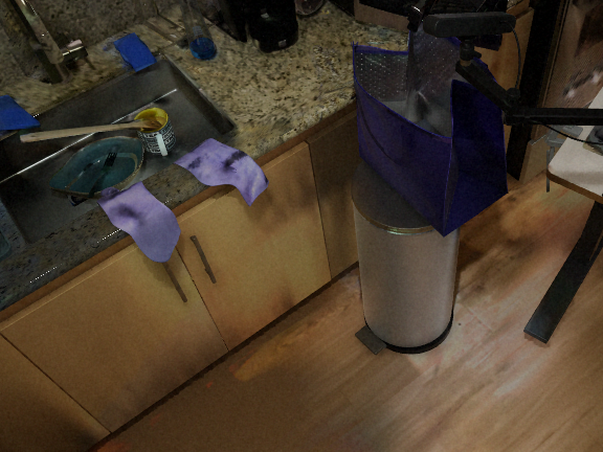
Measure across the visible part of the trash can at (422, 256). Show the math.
True size ≈ 27.6 cm
Edges: (358, 258), (457, 255)
Size in the image = sqrt((457 - 358)^2 + (258 - 255)^2) = 99 px
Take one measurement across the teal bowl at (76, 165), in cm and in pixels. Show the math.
True size ≈ 23.1 cm
Edges: (49, 188), (143, 152)
Size in the image = sqrt((143 - 49)^2 + (188 - 152)^2) = 101 px
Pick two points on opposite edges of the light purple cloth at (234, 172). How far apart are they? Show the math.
True size ≈ 18.9 cm
Edges: (189, 150), (265, 188)
Size in the image = sqrt((265 - 189)^2 + (188 - 150)^2) = 85 px
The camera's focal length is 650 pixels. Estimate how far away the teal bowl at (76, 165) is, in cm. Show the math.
Depth = focal length * true size / size in the image = 650 * 23.1 / 101 = 148.7 cm
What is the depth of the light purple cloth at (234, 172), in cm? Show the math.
Depth = focal length * true size / size in the image = 650 * 18.9 / 85 = 144.5 cm
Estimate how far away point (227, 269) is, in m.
1.735
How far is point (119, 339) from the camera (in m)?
1.631
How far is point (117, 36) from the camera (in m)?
1.734
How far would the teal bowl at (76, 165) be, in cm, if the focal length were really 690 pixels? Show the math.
Depth = focal length * true size / size in the image = 690 * 23.1 / 101 = 157.8 cm
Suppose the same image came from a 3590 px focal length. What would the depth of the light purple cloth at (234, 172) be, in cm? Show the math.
Depth = focal length * true size / size in the image = 3590 * 18.9 / 85 = 798.2 cm
